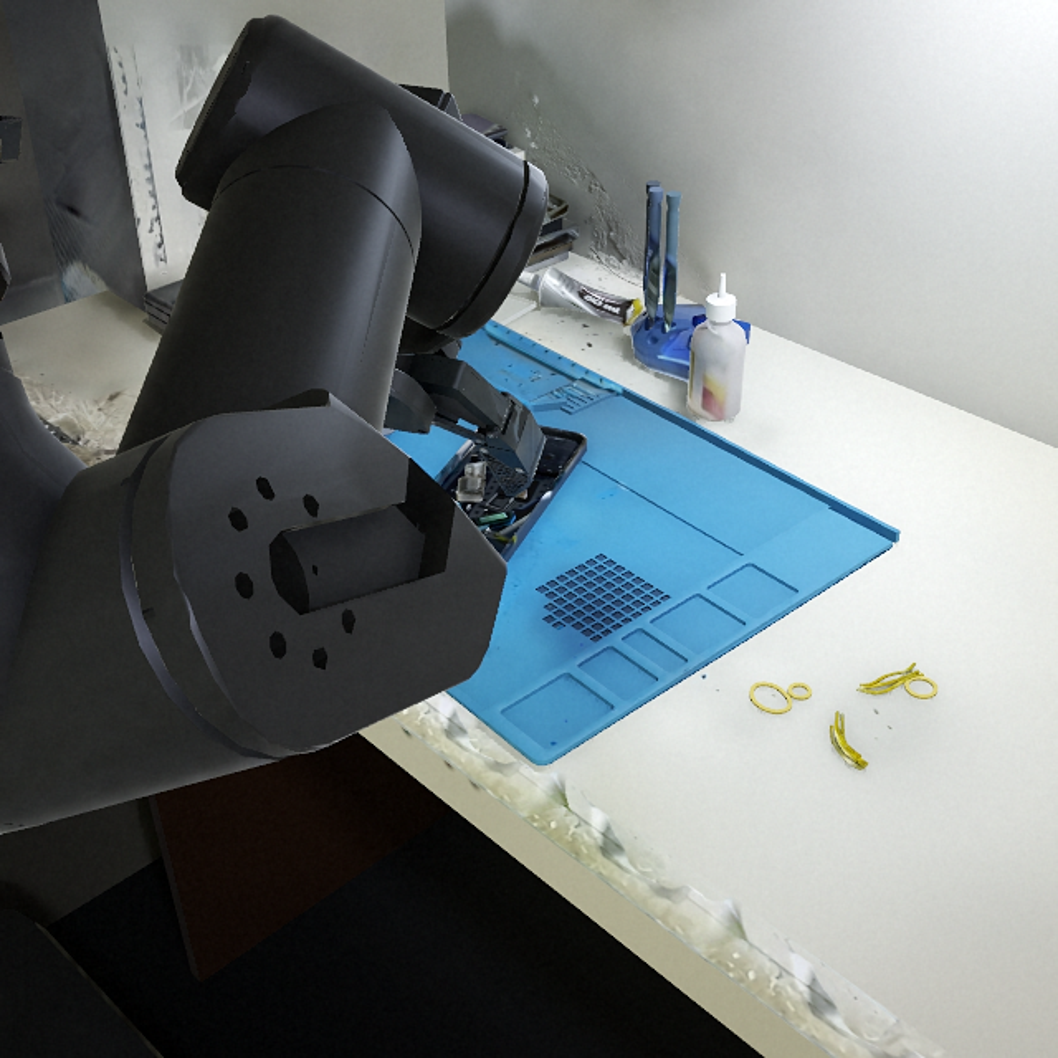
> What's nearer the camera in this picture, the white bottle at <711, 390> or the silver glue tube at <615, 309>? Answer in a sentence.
That's the white bottle.
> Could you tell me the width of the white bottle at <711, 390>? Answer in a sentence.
It's about 3.7 cm across.
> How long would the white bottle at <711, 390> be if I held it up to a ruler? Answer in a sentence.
It's 7.0 cm long.
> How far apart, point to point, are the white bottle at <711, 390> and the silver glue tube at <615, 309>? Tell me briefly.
Roughly 18.4 cm in a straight line.
